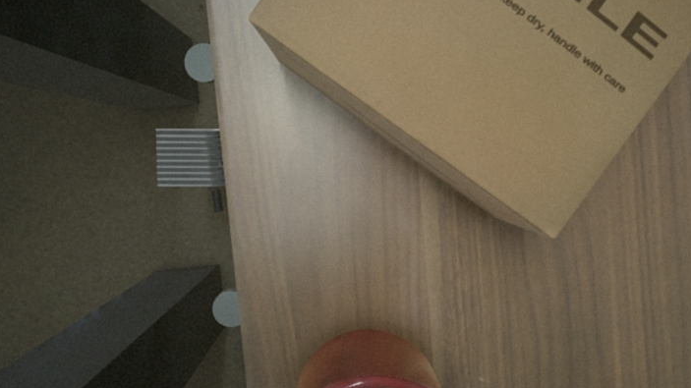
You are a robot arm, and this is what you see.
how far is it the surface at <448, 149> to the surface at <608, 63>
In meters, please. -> 0.070
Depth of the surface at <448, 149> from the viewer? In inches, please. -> 7.9
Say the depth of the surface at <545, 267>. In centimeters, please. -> 29.3
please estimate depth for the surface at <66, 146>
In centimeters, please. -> 114.6
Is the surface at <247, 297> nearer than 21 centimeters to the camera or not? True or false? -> False.
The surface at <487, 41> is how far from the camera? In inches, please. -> 7.6
